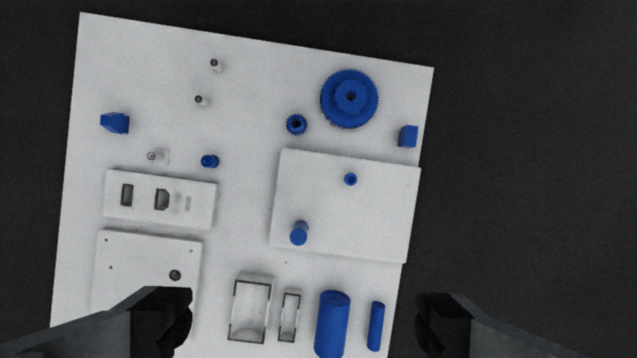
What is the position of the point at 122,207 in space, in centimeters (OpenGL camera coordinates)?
(-20.9, -3.0, -25.9)

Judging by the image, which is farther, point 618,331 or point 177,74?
point 618,331

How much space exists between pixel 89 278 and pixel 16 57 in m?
0.25

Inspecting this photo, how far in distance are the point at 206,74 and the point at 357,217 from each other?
0.22m

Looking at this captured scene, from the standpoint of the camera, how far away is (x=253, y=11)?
26.9 centimetres

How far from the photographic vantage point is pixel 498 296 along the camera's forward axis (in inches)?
11.44

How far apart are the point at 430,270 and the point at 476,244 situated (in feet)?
0.20

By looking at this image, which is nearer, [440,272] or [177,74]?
[177,74]

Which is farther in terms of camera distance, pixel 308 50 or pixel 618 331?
pixel 618 331

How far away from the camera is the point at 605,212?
0.946 feet

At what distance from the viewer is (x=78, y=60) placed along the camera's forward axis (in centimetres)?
25.9

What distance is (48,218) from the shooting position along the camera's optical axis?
0.900 ft

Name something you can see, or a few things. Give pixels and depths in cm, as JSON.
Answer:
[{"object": "large blue gear", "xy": [334, 84], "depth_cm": 25.7}, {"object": "thin blue rod", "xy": [375, 312], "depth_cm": 26.6}, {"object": "blue block", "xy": [109, 120], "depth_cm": 23.7}, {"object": "large blue cylinder", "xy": [337, 333], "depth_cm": 24.6}]

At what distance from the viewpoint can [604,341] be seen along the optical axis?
0.30 m

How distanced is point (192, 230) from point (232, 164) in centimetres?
8.7

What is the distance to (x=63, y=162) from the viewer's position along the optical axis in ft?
0.89

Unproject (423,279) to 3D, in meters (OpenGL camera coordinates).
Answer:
(0.124, -0.119, -0.288)

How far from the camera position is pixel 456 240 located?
28.6cm
